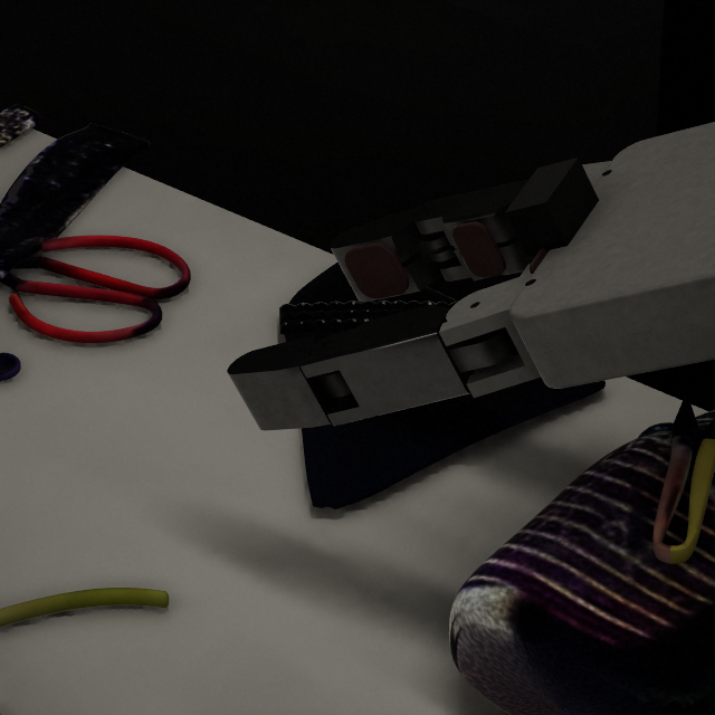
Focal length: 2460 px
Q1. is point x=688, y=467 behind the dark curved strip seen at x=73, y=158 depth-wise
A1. No

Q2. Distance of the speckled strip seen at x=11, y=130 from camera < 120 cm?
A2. No

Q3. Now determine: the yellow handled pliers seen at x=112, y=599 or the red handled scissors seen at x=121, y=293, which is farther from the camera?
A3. red handled scissors

